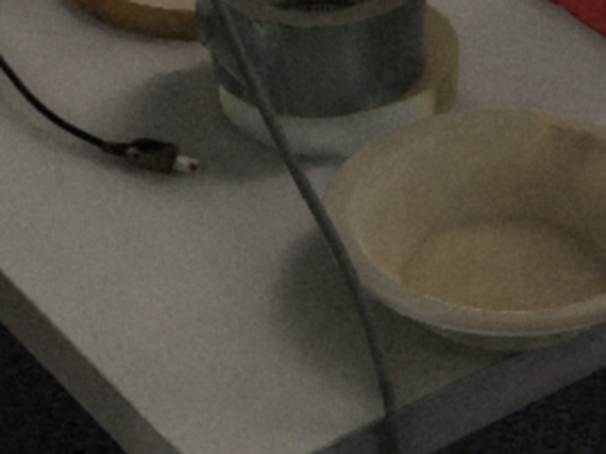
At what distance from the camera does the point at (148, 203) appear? roughly 1062mm
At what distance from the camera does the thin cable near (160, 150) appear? roughly 1080mm
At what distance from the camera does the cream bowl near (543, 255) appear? roughly 1021mm
